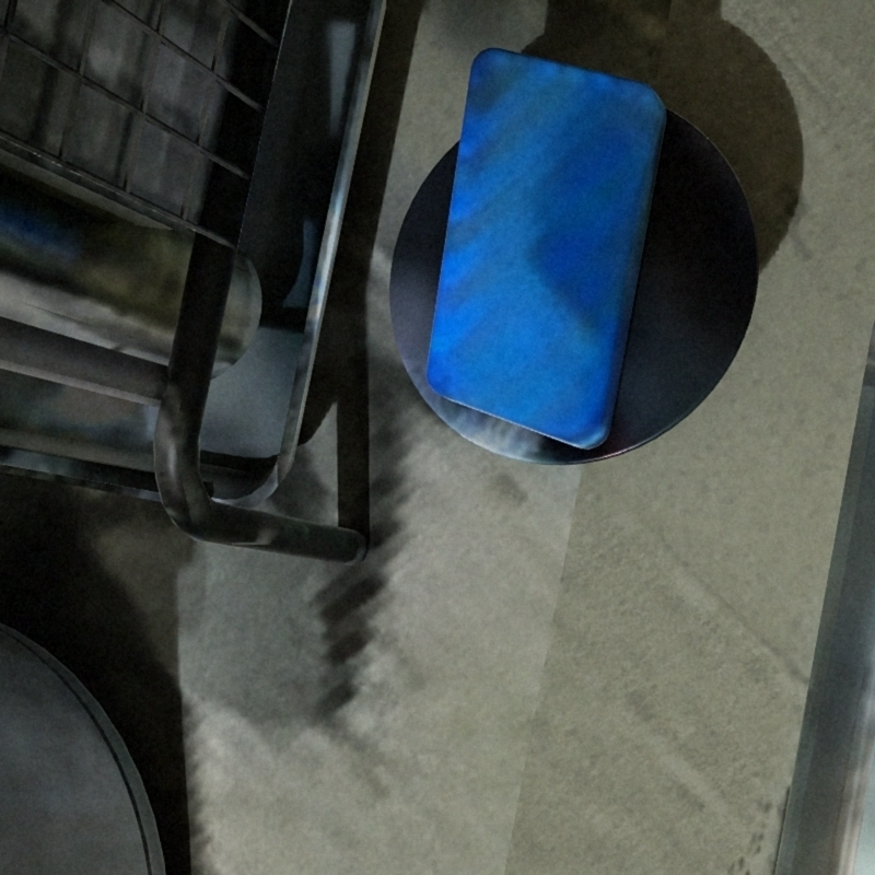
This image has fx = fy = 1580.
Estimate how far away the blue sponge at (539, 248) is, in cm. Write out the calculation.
Physical size ≈ 12.4 cm
Edge pixels: (509, 421), (573, 65)
Size in pixels = √((573 - 509)² + (421 - 65)²) = 362 px
Distance = focal length · physical size / size in pixels = 1580 · 12.4 / 362 = 54.1 cm
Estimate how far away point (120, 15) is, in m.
0.451
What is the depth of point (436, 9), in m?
0.659
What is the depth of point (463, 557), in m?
0.623
